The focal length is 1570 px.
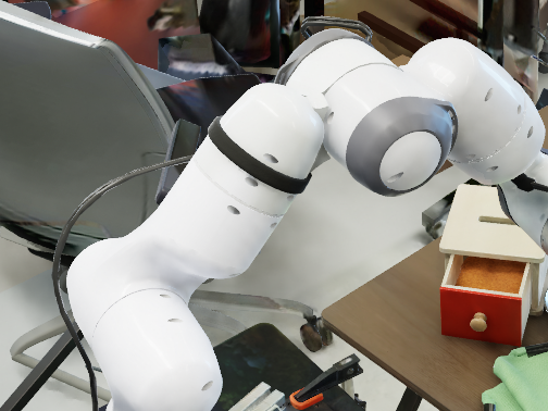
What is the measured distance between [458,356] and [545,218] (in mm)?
416

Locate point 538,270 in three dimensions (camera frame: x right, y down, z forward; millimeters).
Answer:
(373, 91, 2222)

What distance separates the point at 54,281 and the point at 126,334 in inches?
3.71

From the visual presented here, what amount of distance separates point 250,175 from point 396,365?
2.439 feet

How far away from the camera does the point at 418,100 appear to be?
1.545 m

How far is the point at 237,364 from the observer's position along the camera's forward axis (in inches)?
85.57

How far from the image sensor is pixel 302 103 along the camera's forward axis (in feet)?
5.101

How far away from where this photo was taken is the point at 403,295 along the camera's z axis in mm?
2328

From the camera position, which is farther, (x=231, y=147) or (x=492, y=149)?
(x=492, y=149)

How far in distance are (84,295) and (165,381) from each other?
0.538 ft

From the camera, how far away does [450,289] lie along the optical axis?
2.189 meters

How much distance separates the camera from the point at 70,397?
319.8 cm

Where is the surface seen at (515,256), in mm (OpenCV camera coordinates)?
(339, 71, 2209)

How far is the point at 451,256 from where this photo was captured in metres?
2.240

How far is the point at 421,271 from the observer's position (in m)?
2.368

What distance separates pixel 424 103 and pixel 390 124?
0.049 meters

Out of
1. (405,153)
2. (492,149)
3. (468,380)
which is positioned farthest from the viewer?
(468,380)

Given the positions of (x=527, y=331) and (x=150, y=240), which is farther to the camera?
(x=527, y=331)

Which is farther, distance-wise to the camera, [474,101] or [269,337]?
[269,337]

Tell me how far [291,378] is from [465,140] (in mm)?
613

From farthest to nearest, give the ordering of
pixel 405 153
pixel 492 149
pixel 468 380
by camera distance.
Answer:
1. pixel 468 380
2. pixel 492 149
3. pixel 405 153

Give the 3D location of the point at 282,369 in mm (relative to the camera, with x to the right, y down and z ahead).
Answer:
(11, 225, 2159)

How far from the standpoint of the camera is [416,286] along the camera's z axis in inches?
92.17
